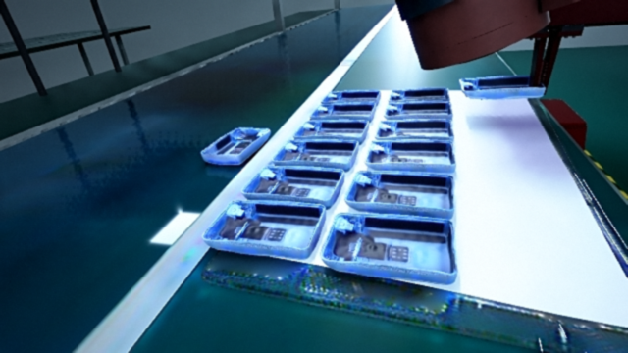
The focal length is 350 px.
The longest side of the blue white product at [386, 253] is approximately 101 millimeters.
